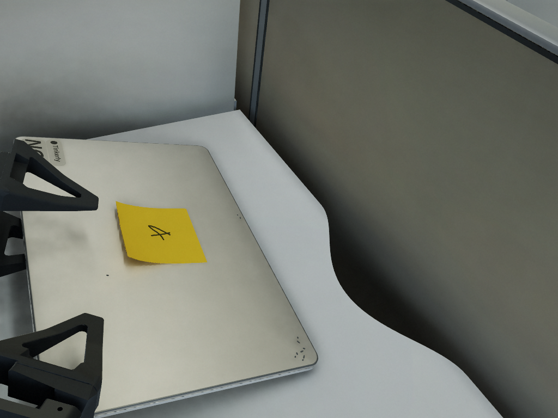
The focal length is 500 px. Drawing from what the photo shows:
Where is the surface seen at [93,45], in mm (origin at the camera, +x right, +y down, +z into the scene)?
(-208, -183, 558)

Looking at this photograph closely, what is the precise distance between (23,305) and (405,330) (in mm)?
393

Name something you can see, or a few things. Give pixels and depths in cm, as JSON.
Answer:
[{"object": "yellow sticky note", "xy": [165, 225], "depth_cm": 49.1}]

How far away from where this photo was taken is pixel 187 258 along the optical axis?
1.532 feet

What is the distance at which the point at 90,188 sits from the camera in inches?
19.51

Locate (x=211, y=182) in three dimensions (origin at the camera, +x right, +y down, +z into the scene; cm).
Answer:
(-7.8, -3.1, 57.5)

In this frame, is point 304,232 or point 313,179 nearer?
point 304,232

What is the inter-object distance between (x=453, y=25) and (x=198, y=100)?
0.375 m

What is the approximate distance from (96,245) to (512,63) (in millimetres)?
368

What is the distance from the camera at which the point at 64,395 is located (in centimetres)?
25.6

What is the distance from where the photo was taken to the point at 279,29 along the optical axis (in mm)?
625

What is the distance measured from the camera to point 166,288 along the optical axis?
0.431 metres

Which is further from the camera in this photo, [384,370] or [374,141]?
[374,141]

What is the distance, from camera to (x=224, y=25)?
0.623 meters

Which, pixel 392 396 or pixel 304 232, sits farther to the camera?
pixel 304 232

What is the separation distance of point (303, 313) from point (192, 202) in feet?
0.554

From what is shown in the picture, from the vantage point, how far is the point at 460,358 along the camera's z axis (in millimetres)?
494

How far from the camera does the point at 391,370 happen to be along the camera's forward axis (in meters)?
0.443
